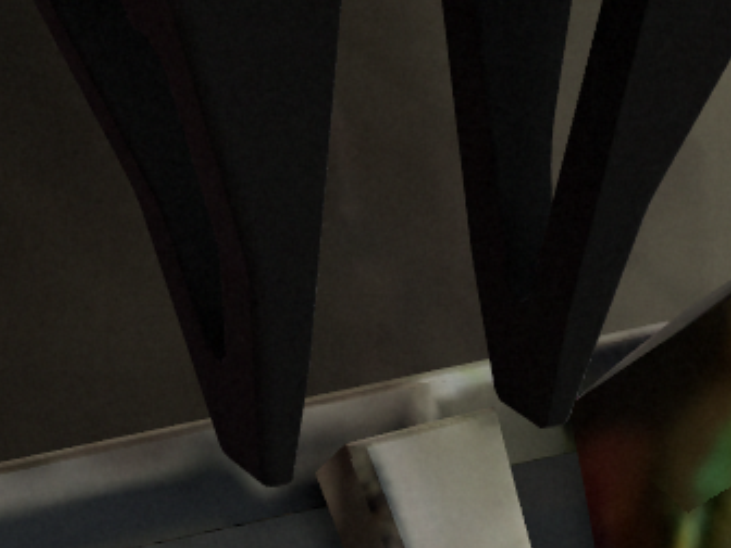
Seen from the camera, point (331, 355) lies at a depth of 1589 mm.
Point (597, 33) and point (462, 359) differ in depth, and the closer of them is point (597, 33).
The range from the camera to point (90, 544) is 586 mm.
